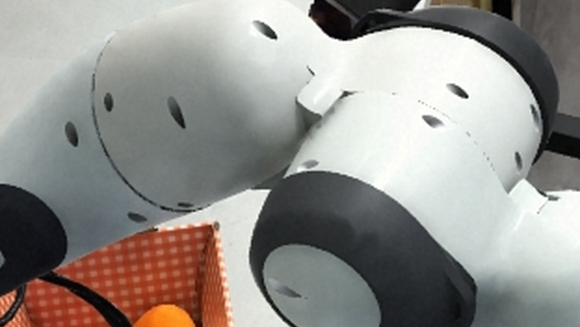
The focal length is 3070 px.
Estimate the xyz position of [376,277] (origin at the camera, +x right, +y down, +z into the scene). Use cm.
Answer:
(4.4, 5.8, 155.0)

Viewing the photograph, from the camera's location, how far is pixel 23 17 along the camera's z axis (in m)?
2.703

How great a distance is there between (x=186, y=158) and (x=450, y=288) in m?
0.168

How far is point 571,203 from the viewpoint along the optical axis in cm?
161.6

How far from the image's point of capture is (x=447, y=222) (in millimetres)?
1574

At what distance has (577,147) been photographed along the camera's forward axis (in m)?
2.025

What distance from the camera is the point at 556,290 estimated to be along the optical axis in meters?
1.587

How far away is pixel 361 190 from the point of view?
155.7 cm

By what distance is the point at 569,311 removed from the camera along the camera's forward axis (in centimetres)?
158.8

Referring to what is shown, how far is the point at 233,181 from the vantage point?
1.653 meters

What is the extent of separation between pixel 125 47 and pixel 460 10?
0.596ft

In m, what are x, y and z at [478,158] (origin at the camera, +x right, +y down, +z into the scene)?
(0.098, -0.002, 1.597)

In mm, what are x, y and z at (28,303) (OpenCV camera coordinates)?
(-202, 109, 2387)

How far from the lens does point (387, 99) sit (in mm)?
1602

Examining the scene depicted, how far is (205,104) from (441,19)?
13.9 centimetres
